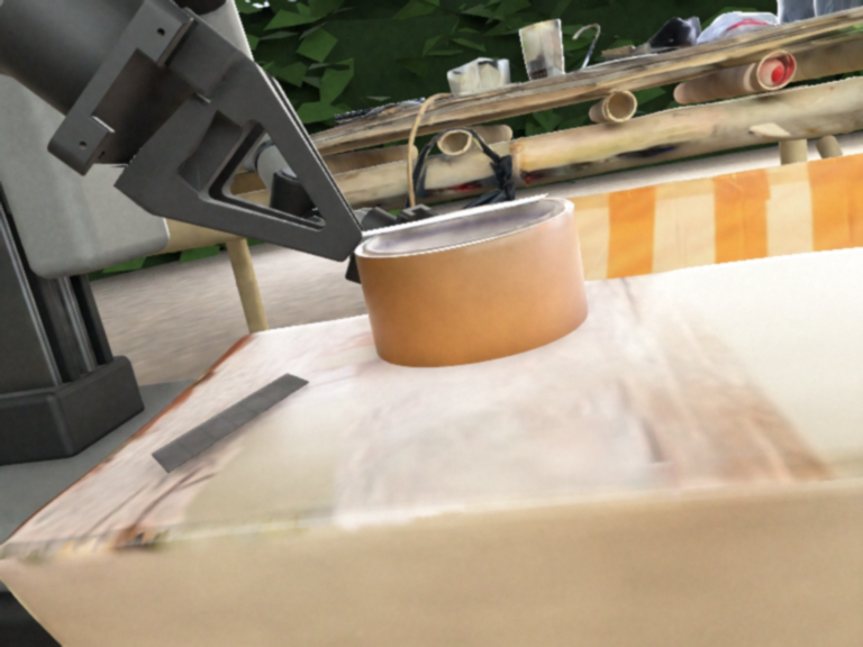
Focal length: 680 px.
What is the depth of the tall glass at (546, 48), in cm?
109.8
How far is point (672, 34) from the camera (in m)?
1.188
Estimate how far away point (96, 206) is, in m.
0.754
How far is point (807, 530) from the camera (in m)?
0.151
